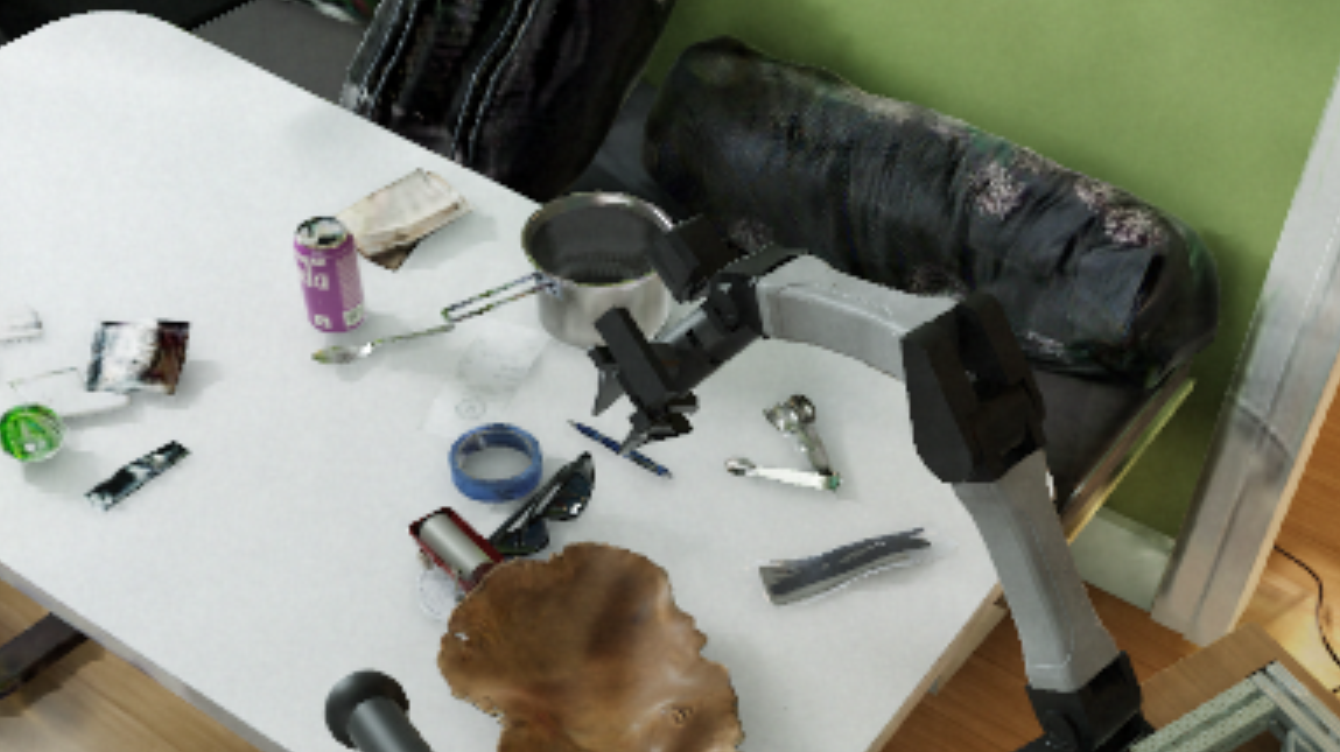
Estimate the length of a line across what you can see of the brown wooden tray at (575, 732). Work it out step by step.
Real size ≈ 20.7 cm
Opposite edges: (500, 728), (699, 629)
Size in the image = sqrt((699 - 500)^2 + (728 - 629)^2) = 222 px
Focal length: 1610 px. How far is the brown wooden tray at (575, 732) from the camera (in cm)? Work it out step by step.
Depth = focal length * real size / size in the image = 1610 * 20.7 / 222 = 150.1 cm
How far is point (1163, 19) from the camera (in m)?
2.021
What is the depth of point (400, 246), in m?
1.915
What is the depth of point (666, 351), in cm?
143.4
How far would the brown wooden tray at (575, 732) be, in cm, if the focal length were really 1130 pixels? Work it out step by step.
Depth = focal length * real size / size in the image = 1130 * 20.7 / 222 = 105.4 cm
